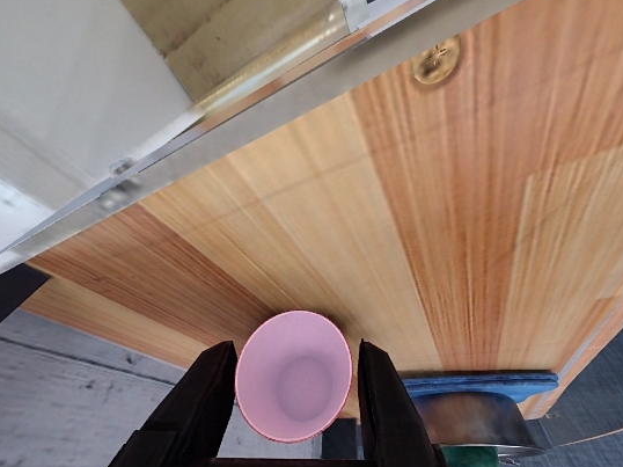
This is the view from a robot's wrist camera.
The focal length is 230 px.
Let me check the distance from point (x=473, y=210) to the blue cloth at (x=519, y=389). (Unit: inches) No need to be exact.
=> 6 in or so.
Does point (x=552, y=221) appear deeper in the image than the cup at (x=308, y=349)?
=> No.
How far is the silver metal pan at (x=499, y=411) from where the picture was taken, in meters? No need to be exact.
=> It's about 0.12 m away.
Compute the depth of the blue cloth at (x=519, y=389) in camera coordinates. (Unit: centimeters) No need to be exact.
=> That's 13 cm.
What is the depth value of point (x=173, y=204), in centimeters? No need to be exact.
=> The depth is 6 cm.
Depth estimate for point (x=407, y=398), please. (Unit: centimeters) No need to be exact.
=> It's about 7 cm away.
